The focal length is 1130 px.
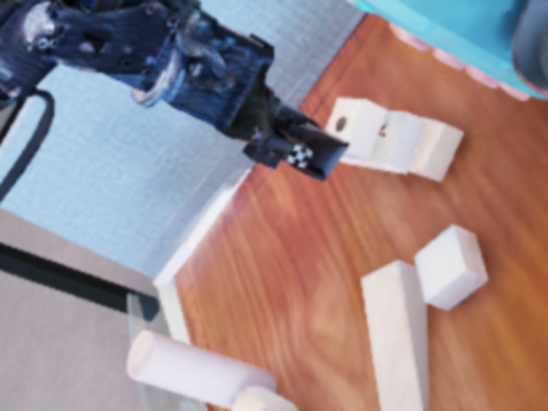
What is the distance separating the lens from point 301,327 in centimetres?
68.9

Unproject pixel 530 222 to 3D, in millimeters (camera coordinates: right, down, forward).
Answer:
(122, 9, 564)

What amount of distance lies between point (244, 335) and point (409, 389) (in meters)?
0.18

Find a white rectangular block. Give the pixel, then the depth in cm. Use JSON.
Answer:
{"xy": [391, 154], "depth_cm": 62.5}

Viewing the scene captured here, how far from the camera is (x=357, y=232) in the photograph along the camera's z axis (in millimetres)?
676

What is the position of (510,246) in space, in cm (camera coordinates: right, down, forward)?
(11.4, 2.1, 56.9)

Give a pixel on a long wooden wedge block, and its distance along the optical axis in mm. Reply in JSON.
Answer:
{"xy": [401, 353], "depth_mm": 589}

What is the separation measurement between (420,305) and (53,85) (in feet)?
1.46

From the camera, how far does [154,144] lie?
966 mm

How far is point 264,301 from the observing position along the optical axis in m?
0.73

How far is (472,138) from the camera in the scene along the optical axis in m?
0.62

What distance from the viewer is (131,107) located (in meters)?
0.95

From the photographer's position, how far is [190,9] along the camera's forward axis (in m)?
0.53

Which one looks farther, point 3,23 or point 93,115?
point 93,115

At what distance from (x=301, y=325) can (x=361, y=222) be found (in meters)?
0.07

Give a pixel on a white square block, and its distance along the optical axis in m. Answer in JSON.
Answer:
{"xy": [446, 283], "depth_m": 0.573}

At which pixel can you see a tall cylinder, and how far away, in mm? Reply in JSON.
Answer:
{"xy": [214, 379], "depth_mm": 663}

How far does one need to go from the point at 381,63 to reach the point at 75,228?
0.39 m

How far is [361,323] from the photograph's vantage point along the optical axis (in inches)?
25.30

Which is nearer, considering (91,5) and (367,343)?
(91,5)

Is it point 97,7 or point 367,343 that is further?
point 367,343
